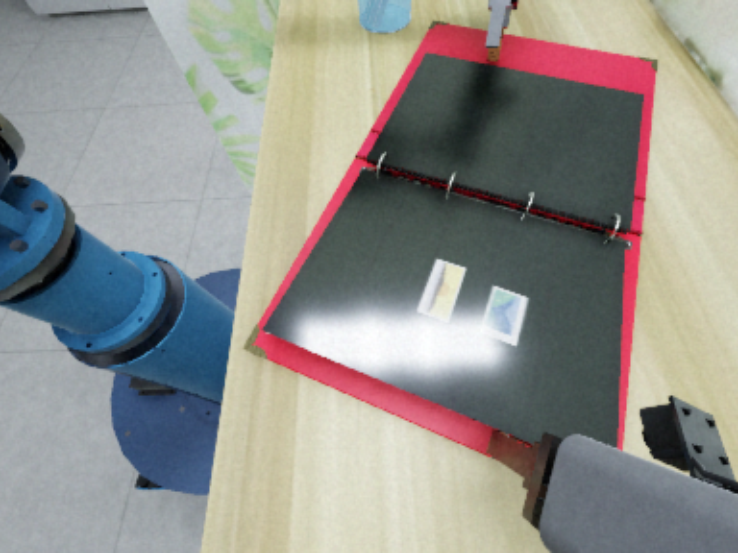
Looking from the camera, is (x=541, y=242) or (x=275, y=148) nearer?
(x=541, y=242)

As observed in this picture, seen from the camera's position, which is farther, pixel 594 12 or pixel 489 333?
pixel 594 12

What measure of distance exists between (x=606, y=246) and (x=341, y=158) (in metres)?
0.30

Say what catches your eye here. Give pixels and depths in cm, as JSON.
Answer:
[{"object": "photo album", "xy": [477, 310], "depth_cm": 29.6}]

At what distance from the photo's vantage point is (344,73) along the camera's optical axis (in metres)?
0.49

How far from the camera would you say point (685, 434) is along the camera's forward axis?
149mm

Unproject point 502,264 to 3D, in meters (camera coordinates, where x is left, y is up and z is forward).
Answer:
(-0.127, 0.012, 0.320)

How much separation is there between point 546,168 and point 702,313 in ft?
0.65

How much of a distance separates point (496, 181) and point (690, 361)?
9.35 inches

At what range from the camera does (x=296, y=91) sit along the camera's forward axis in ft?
1.58

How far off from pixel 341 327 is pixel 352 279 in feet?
0.16

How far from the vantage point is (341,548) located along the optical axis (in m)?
0.25

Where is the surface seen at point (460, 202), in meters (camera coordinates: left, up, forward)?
(-0.099, 0.079, 0.362)

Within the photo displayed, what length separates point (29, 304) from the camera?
31.8 centimetres

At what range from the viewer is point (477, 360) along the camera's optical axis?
0.893ft

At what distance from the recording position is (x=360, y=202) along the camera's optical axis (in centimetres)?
36.5

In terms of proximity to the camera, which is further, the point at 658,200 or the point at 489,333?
the point at 658,200

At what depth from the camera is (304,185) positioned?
40.3cm
